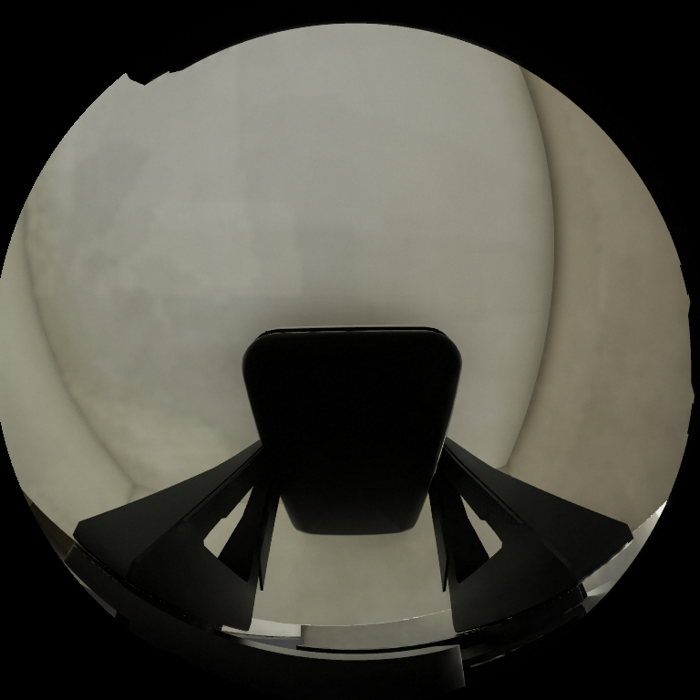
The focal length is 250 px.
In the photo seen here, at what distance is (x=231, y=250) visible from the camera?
74mm

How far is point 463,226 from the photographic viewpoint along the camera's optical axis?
0.244 ft

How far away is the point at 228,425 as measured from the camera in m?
0.107

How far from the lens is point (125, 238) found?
65 millimetres

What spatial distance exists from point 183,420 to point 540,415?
191 millimetres

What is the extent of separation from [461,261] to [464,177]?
0.032 metres

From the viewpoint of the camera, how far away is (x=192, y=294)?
0.080 meters

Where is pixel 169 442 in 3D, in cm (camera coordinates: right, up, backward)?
(-10.8, -5.6, -11.3)

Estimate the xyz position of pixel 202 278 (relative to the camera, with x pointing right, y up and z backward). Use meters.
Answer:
(-0.055, 0.027, -0.077)

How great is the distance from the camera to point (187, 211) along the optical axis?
66 millimetres

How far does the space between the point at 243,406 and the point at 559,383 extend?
14.9 centimetres

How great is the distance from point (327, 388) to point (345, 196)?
0.198 ft

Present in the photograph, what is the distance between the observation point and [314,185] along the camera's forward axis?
67mm

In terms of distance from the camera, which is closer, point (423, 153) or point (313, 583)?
point (423, 153)

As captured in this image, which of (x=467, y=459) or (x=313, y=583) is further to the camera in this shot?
(x=313, y=583)

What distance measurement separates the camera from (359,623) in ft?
0.213
